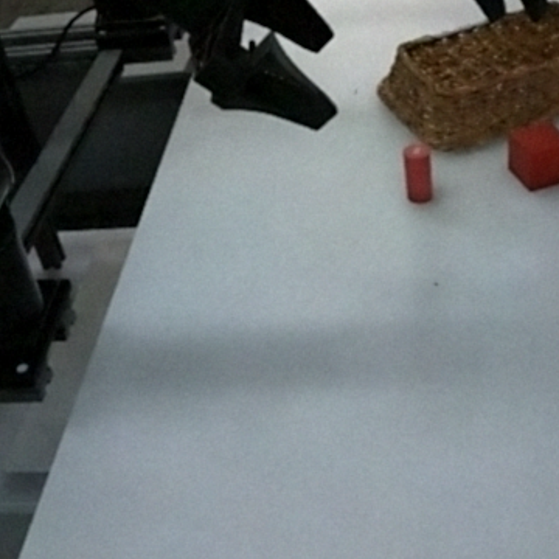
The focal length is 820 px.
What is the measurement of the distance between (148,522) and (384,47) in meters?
0.77

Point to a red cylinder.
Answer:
(418,160)

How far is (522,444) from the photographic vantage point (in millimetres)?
641

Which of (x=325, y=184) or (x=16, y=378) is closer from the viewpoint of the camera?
(x=16, y=378)

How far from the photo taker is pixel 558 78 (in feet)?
3.09

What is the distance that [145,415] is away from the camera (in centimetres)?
71.4

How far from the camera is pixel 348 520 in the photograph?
616 mm

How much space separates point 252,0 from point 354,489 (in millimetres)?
365

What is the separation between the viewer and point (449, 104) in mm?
915

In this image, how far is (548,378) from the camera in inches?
26.85

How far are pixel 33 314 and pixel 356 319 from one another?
0.28 meters

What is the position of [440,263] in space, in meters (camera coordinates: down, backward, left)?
(-0.017, -0.800, -0.156)

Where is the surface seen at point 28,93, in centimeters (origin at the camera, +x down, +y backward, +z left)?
(-26.0, -112.2, 35.1)

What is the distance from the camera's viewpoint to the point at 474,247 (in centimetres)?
80.9

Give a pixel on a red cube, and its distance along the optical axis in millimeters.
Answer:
(527, 146), 838 millimeters

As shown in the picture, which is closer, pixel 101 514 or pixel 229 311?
pixel 101 514

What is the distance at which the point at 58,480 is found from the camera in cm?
67.8

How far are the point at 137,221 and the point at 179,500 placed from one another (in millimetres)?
1605

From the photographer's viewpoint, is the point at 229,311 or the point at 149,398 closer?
the point at 149,398
